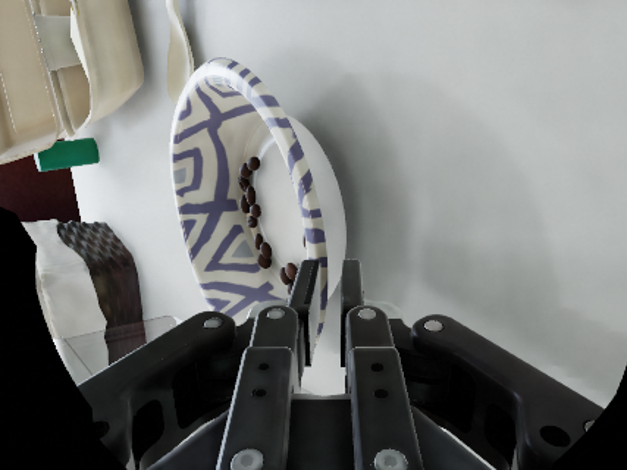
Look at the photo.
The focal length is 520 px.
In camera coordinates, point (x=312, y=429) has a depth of 109 mm.
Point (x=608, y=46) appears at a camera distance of 128 mm.
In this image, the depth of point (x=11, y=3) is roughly 538 mm.
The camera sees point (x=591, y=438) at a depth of 15 mm.
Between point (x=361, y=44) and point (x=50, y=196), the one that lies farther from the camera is point (x=50, y=196).
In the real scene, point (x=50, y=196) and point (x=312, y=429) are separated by 1284 mm, point to point.
